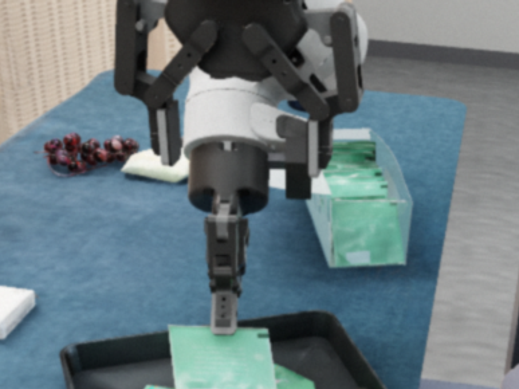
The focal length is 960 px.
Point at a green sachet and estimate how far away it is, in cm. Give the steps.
Position in the image: (244, 372)
Endpoints: (173, 366), (273, 367)
Size in pixels = sqrt((273 - 173)^2 + (367 - 366)^2) = 100 px
Real size: about 8.8 cm
Depth = focal length * real size / size in pixels = 960 * 8.8 / 100 = 84.5 cm
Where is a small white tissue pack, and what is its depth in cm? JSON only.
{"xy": [8, 309], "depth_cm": 99.7}
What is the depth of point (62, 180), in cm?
135.4
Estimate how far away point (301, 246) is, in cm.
121.7
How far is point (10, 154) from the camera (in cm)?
142.5
